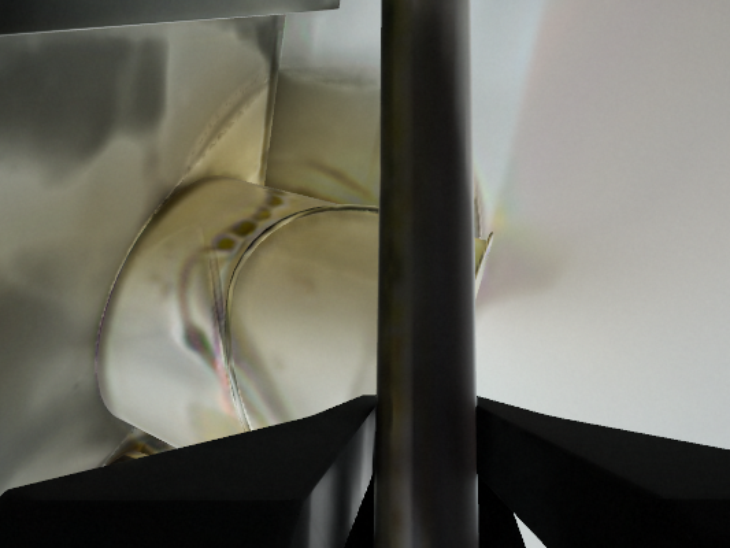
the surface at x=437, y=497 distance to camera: 8.4 centimetres
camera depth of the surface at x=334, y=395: 38.6 centimetres
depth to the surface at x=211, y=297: 41.5 centimetres
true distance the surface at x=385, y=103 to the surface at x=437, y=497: 5.2 centimetres
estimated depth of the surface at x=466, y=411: 8.6 centimetres
